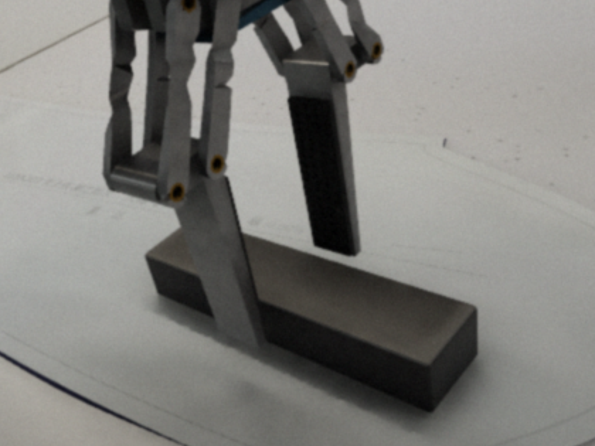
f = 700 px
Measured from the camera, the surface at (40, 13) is 92.4 cm away.
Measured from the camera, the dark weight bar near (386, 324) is 26.5 cm away.
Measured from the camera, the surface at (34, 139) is 54.5 cm away.
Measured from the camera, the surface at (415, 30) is 59.7 cm away.
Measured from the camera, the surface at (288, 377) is 28.5 cm away.
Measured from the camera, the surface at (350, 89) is 52.2 cm away.
